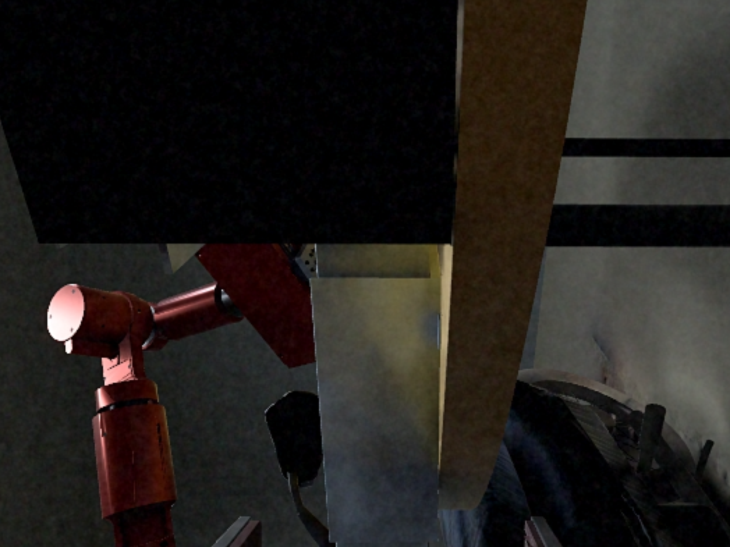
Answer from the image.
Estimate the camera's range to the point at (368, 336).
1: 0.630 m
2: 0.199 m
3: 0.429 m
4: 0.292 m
2
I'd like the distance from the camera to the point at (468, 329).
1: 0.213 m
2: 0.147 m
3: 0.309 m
2
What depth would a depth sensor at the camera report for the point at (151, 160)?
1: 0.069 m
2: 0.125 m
2
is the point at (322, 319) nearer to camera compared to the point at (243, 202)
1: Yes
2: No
2
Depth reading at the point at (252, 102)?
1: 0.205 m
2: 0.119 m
2
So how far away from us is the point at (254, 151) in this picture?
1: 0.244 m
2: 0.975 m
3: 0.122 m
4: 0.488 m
3
